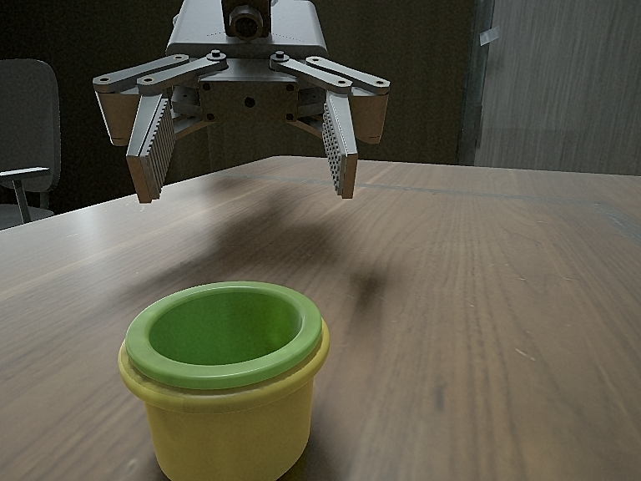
I want to know how far the spot at (99, 315) is from the camera. Report lengths in cm. about 19.7 cm
Please compare the green cup at (198, 343) and the spot at (386, 53) and say which is nearer to the camera. the green cup at (198, 343)
How far is it from the spot at (601, 235) over to the green cup at (198, 343)? Report lengths in cm. about 32.4 cm
Who's farther from the camera here, the spot at (184, 62) or the spot at (601, 235)? the spot at (601, 235)
what depth is the spot at (278, 439) at
Report lengths in cm. about 10.3 cm
What's the distance from my viewpoint to the spot at (582, 164)? Report lengths in cm. about 159.8 cm
Depth reading at the spot at (272, 281)? Report lengths in cm. about 23.7 cm
